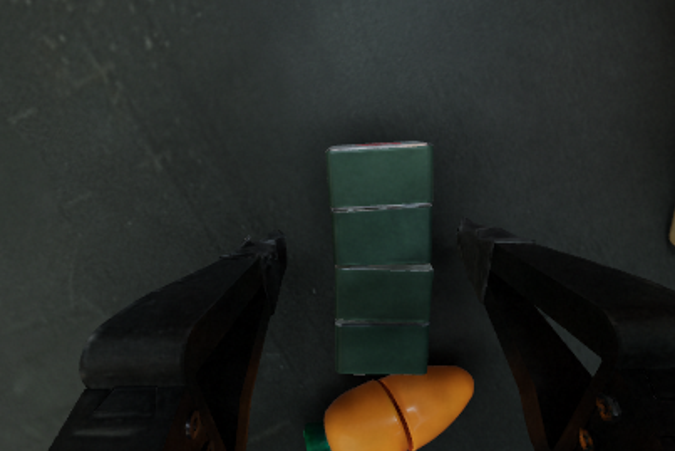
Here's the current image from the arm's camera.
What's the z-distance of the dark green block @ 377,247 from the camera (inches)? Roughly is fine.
Roughly 6in.

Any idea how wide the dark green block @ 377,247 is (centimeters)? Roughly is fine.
My estimate is 2cm.

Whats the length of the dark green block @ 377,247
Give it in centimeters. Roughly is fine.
I'd say 4cm.

